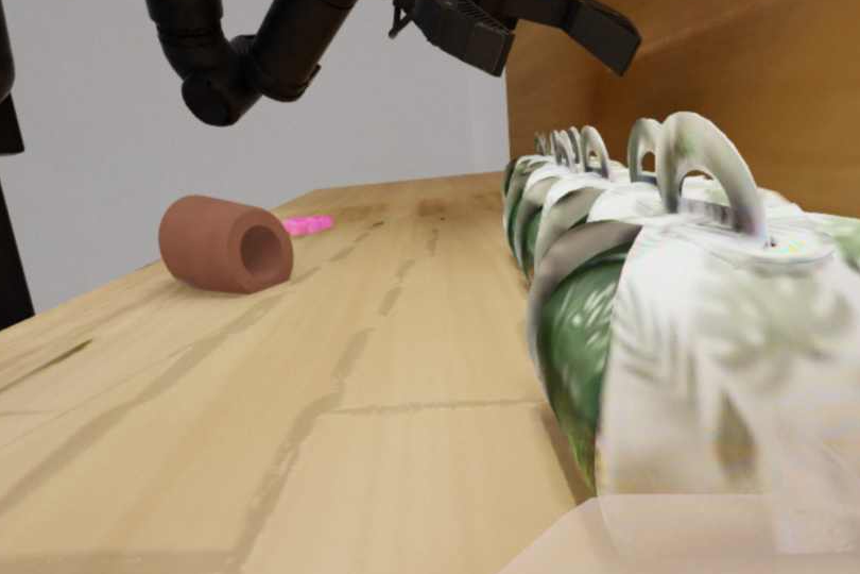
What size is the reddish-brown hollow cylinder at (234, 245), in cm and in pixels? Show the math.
Actual size ≈ 8.7 cm
Edge pixels: (158, 238), (292, 252)
Apparent size = √((292 − 158)² + (252 − 238)²) = 135 px
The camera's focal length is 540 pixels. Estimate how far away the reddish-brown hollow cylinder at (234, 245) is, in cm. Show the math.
Depth = focal length × actual size / apparent size = 540 × 8.7 / 135 = 34.8 cm
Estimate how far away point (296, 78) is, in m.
0.638
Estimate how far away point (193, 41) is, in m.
0.637
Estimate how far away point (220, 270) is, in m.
0.332
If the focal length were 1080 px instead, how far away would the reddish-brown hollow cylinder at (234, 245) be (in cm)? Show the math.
Depth = focal length × actual size / apparent size = 1080 × 8.7 / 135 = 69.6 cm
